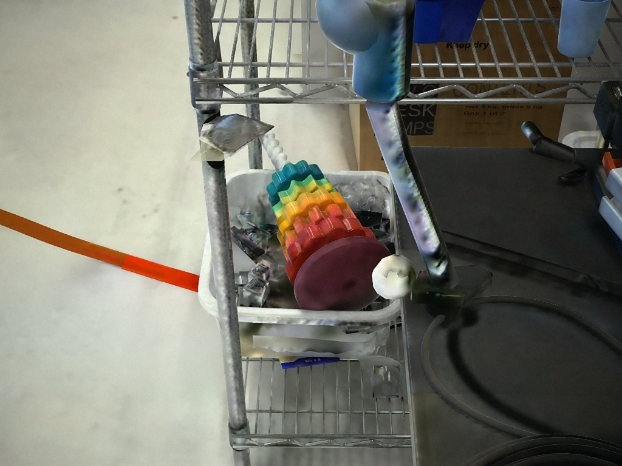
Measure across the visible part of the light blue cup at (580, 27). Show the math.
Real size: about 4.3 cm
Edge pixels: (559, 25), (601, 30)
Size in the image = sqrt((601 - 559)^2 + (30 - 25)^2) = 42 px
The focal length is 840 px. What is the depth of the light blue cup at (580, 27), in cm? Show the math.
Distance from the camera = focal length * real size / size in the image = 840 * 4.3 / 42 = 86.0 cm
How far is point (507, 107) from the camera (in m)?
1.794
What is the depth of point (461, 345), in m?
0.534
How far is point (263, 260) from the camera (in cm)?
133.8
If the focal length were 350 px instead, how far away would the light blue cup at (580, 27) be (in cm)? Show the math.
Distance from the camera = focal length * real size / size in the image = 350 * 4.3 / 42 = 35.8 cm
